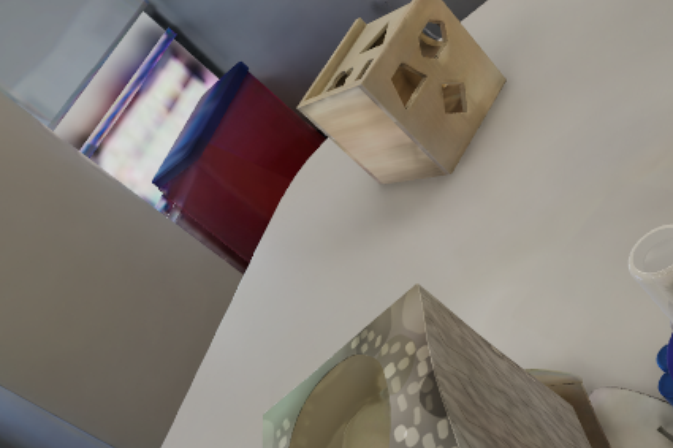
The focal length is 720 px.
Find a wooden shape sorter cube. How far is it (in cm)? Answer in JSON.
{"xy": [396, 130], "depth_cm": 74.7}
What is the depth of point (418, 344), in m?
0.30
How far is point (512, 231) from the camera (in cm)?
63.2
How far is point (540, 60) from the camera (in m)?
0.78
